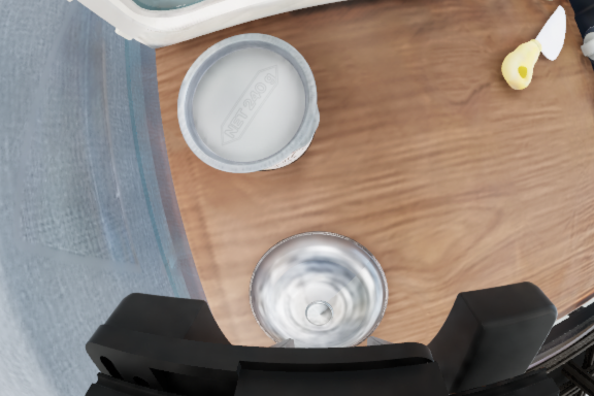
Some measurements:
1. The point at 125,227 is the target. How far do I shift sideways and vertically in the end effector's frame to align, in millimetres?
You'd move 267 millimetres to the left and 32 millimetres down.
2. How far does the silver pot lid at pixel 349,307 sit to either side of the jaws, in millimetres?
Close to 12 millimetres to the right.
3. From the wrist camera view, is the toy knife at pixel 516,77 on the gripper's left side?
No
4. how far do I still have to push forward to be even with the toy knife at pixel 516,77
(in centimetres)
About 7.9 centimetres.
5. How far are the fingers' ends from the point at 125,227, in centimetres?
Around 32.8 centimetres to the point at 125,227.
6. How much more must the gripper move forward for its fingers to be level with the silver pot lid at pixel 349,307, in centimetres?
3.2 centimetres ahead.
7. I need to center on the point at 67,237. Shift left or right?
The point at 67,237? left.
